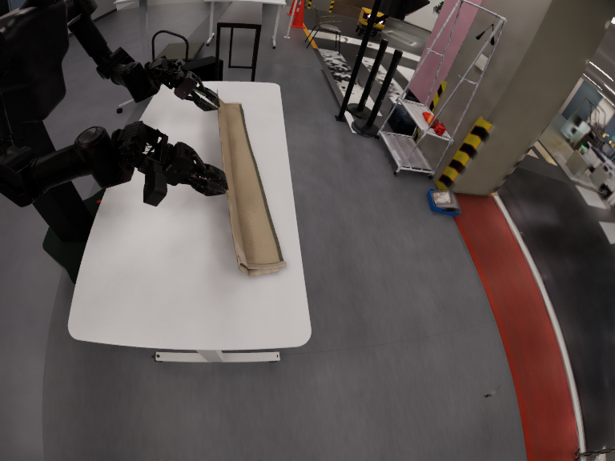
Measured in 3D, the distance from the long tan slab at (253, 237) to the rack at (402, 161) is 2.0 m.
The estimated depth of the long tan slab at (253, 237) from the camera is 0.7 m.
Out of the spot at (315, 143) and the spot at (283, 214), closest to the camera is the spot at (283, 214).
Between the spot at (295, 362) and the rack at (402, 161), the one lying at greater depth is the rack at (402, 161).
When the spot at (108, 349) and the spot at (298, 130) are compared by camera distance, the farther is the spot at (298, 130).
